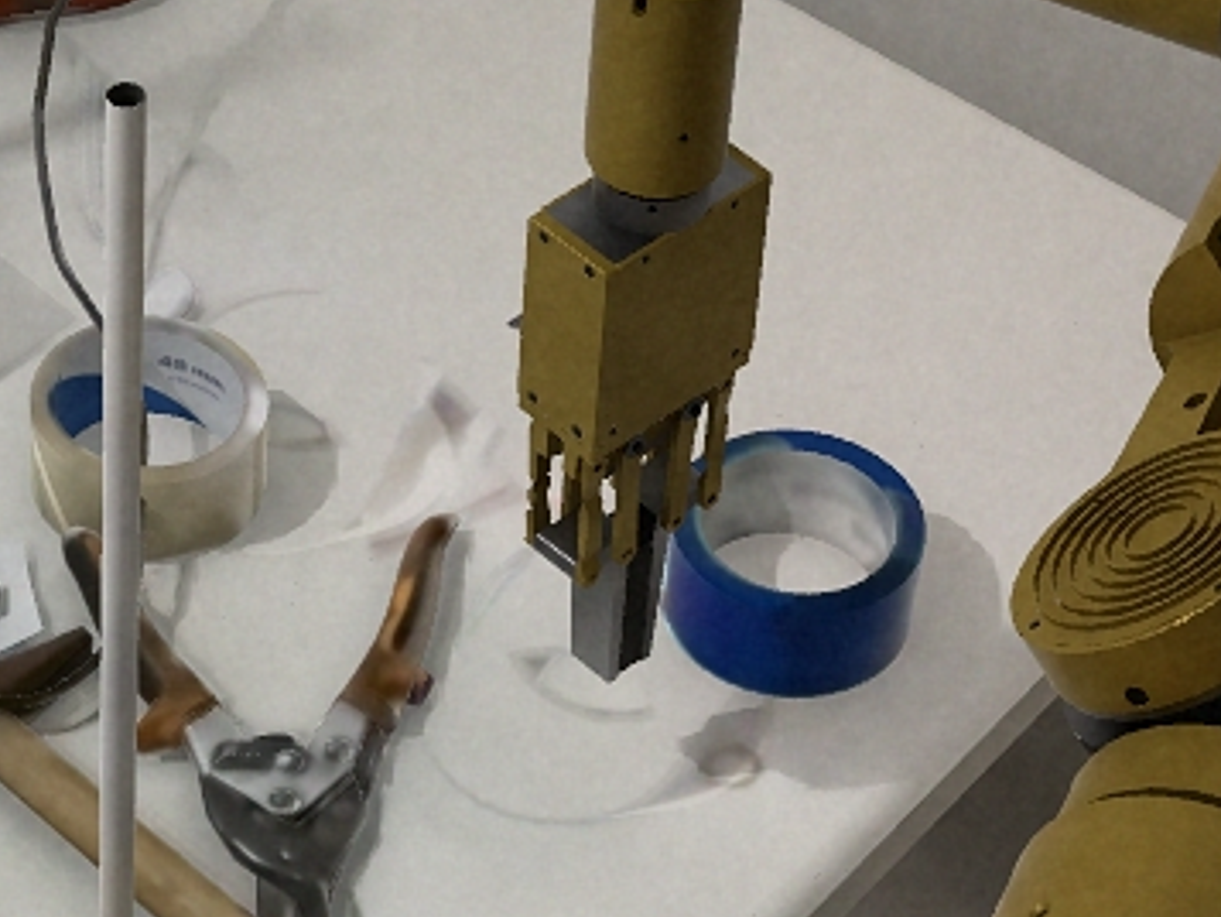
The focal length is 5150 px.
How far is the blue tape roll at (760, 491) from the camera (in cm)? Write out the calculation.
Actual span ≈ 11.4 cm
Edges: (769, 694), (817, 431)
Span in pixels = √((817 − 769)² + (694 − 431)²) = 267 px
Distance = focal length × actual span ÷ span in pixels = 5150 × 11.4 ÷ 267 = 219.9 cm
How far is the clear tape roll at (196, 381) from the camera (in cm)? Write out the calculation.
Actual span ≈ 9.5 cm
Edges: (202, 553), (207, 328)
Span in pixels = √((207 − 202)² + (553 − 328)²) = 225 px
Distance = focal length × actual span ÷ span in pixels = 5150 × 9.5 ÷ 225 = 217.4 cm
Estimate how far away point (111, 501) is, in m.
1.609
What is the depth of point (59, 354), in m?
2.089
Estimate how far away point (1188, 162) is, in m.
2.310
